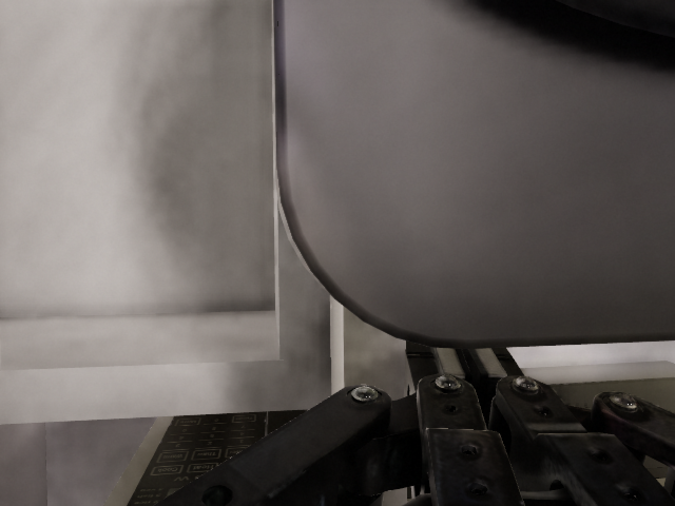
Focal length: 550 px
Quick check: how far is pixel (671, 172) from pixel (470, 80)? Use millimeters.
The estimated distance from pixel (470, 80) to pixel (671, 172) is 27 mm.
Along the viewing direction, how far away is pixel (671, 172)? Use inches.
Seen from the camera, pixel (671, 172) lies at a depth of 3 in.
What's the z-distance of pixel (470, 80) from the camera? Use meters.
From the lens, pixel (470, 80) is about 0.06 m away.
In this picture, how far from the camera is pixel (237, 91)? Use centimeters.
In camera coordinates, pixel (237, 91) has a depth of 29 cm.
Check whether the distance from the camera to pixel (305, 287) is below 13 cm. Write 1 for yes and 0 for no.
0
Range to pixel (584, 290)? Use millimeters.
Looking through the camera, pixel (584, 290) is about 67 mm away.
